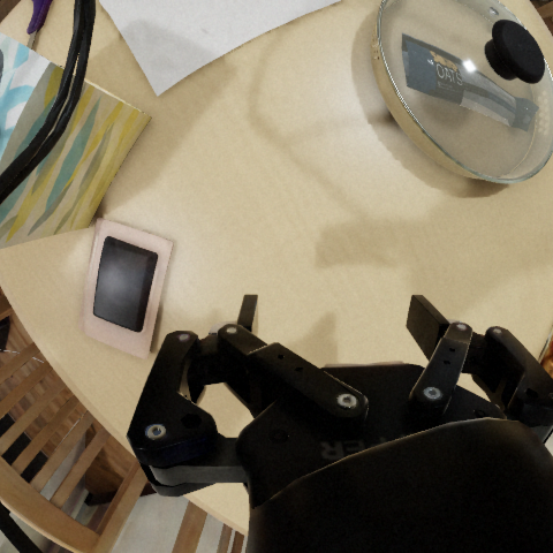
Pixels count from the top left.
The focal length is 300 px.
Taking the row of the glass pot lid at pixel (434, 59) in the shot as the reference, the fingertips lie below it.
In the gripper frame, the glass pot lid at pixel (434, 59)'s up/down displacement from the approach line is 16.8 cm up.
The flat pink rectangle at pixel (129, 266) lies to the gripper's left.
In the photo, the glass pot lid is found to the right of the gripper.
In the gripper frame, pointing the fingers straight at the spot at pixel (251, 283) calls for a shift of 5.5 cm to the left and 1.4 cm down.
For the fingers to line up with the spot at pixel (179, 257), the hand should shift 11.4 cm to the left.
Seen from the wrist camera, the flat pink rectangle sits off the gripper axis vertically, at 0.6 cm up.
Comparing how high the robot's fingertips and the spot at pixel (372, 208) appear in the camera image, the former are lower.
